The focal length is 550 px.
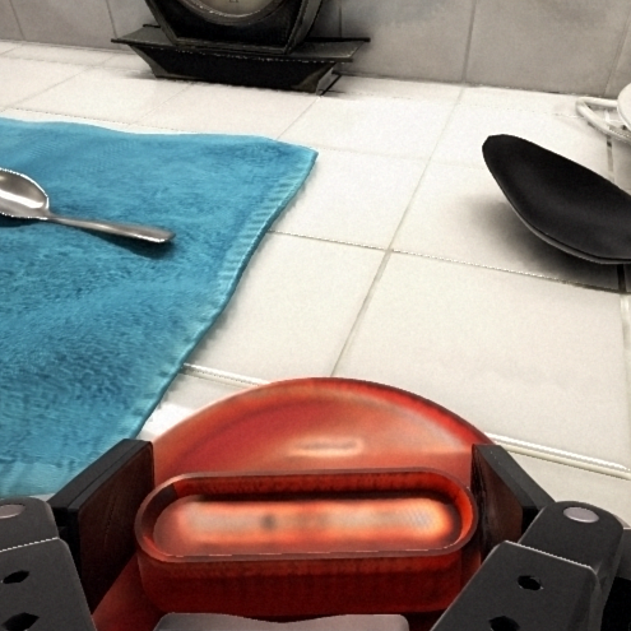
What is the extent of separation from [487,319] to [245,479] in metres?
0.151

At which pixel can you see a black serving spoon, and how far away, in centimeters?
(590, 216), 29.2 centimeters

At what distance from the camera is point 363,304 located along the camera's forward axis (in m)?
0.253

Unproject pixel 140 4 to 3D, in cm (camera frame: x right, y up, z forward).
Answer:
(-15.8, 28.2, 52.7)

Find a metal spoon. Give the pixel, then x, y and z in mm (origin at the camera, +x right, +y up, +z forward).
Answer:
(9, 185), at (-169, 71, 319)

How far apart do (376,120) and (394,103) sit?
0.037 meters

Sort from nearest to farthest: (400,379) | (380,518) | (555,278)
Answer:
(380,518) → (400,379) → (555,278)

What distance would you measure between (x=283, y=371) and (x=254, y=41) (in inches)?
13.68

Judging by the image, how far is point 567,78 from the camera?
441 mm

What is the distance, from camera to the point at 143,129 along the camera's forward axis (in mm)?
416

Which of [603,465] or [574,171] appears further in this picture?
[574,171]

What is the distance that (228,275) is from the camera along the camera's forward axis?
261 mm

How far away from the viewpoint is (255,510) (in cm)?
12.4

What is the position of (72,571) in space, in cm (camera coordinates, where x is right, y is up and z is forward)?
(-2.7, -2.9, 6.1)

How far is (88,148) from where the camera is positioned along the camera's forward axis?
383 millimetres

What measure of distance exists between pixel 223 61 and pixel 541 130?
0.853 ft

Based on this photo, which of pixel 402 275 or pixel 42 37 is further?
pixel 42 37

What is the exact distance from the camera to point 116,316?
238mm

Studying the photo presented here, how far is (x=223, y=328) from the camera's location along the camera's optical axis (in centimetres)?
24.2
